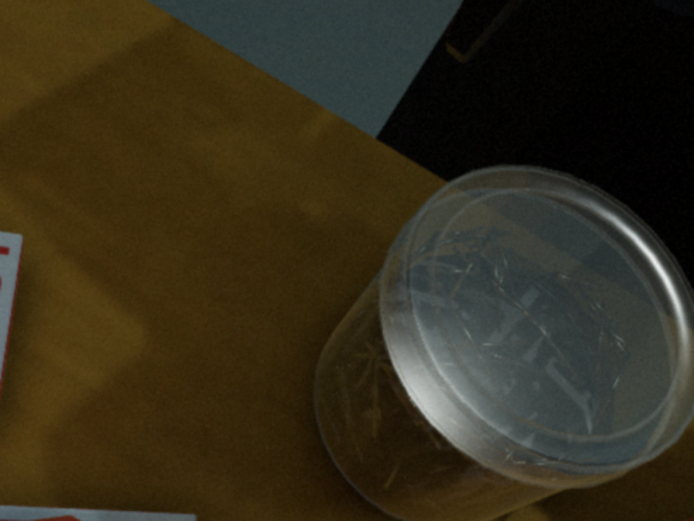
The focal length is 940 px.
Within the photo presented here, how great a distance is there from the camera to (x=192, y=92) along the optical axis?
0.738ft

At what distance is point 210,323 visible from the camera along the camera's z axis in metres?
0.20

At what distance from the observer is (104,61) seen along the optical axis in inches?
8.68

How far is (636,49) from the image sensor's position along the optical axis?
31.7cm

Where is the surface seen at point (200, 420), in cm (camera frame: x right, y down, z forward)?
(-3.0, 3.2, 18.7)

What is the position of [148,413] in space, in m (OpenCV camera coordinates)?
(-0.040, 0.031, 0.184)

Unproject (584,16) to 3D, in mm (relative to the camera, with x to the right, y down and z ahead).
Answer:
(81, -84, 346)

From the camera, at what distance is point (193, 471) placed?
7.16 inches

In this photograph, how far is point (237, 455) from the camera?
0.19 metres

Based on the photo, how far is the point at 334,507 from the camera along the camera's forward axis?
0.19m

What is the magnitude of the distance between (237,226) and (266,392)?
40mm

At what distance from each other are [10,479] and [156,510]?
1.11 inches

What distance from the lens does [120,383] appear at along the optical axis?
18.5 centimetres

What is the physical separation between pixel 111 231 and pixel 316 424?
6.0 cm

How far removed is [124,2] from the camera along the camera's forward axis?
0.757ft
